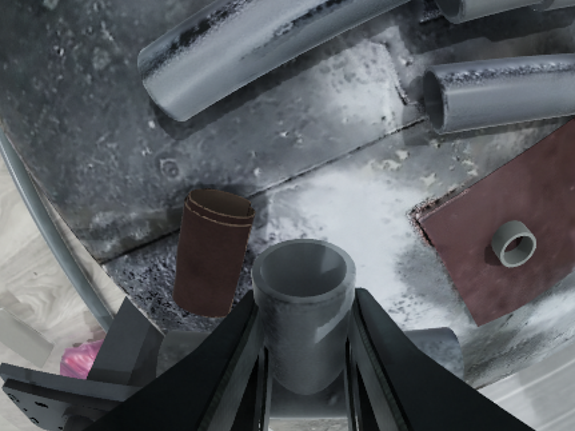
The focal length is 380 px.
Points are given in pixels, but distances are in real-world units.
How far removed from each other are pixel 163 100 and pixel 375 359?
103 millimetres

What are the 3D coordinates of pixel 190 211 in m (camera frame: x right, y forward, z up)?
(-0.041, 0.159, 0.001)

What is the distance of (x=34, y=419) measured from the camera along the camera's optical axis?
27.2cm

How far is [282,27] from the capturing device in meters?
0.107

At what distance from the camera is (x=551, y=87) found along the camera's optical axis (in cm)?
11.5

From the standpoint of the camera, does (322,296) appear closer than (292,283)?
Yes

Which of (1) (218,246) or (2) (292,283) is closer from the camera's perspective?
(2) (292,283)

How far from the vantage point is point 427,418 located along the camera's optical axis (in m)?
0.045

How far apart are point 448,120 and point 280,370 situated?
100 mm

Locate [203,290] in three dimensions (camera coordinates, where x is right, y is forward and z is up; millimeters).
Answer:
(-40, 177, -36)

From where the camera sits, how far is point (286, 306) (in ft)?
0.263

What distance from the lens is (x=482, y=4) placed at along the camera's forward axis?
0.100m

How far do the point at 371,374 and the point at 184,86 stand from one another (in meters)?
0.102

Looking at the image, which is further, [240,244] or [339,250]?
[240,244]

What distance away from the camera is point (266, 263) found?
0.094 meters

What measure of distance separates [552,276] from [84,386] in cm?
33.6

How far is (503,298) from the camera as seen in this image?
19.9cm
